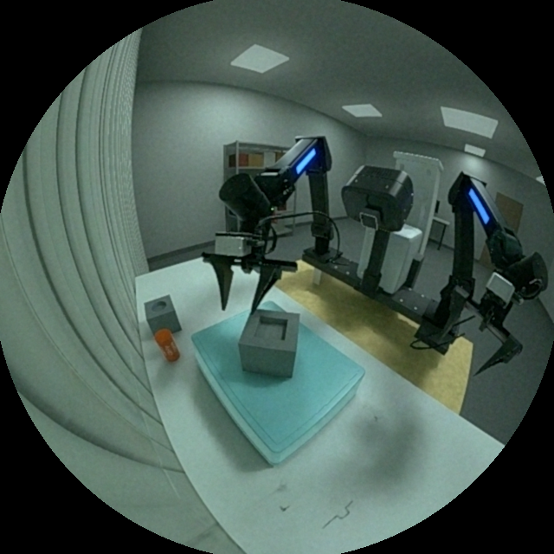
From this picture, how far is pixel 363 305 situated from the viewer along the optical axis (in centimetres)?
70.2

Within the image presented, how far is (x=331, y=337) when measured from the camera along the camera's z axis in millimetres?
533

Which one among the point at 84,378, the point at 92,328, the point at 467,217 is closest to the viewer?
the point at 84,378

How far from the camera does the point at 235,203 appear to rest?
0.286 m

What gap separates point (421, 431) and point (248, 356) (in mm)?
428

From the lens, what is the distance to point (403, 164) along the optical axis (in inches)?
21.27

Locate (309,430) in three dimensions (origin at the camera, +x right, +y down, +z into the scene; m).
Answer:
(0.049, 0.234, 0.231)

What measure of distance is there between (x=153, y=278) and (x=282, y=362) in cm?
77.3

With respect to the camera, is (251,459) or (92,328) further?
(251,459)

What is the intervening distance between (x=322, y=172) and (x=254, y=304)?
43.6 cm

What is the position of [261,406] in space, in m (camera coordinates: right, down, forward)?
(-0.024, 0.205, 0.263)

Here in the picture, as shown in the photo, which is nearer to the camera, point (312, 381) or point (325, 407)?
point (325, 407)

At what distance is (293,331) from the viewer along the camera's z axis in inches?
12.19

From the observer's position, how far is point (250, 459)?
0.245 meters

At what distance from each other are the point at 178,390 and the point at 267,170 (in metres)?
0.530

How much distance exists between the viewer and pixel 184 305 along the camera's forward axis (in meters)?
0.631

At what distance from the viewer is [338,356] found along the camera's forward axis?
35.5cm
